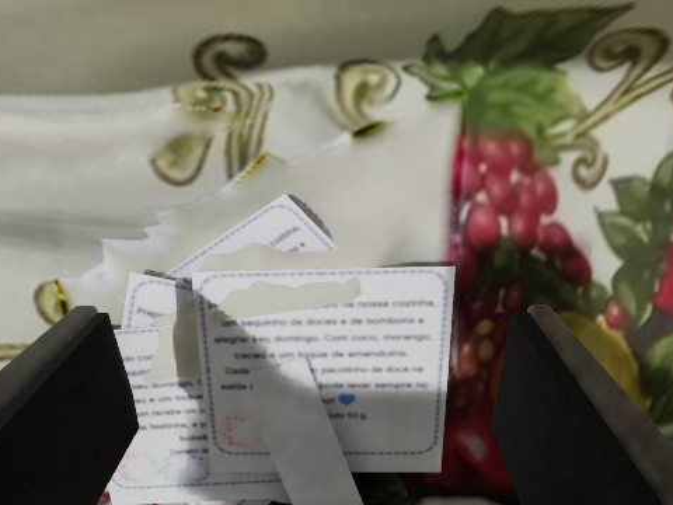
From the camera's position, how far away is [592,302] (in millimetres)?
110

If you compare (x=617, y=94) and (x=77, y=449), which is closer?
(x=77, y=449)

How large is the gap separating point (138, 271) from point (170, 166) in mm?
33

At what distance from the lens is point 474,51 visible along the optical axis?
0.091m

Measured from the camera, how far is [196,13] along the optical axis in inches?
3.03

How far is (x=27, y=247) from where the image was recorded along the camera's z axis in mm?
107

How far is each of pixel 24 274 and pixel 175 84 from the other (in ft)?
0.210

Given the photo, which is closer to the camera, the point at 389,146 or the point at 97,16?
the point at 97,16

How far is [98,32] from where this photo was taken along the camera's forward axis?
77 mm

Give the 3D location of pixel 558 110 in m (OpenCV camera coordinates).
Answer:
(0.051, -0.033, 0.099)

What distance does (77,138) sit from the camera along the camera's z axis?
96 mm

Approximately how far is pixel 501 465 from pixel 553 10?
109 mm

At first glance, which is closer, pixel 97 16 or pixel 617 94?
pixel 97 16

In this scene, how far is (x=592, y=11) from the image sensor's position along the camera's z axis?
0.079m

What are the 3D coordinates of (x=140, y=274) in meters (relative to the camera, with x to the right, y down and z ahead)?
(-0.047, 0.005, 0.105)

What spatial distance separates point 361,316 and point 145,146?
5.9cm

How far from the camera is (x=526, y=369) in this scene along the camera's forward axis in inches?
2.81
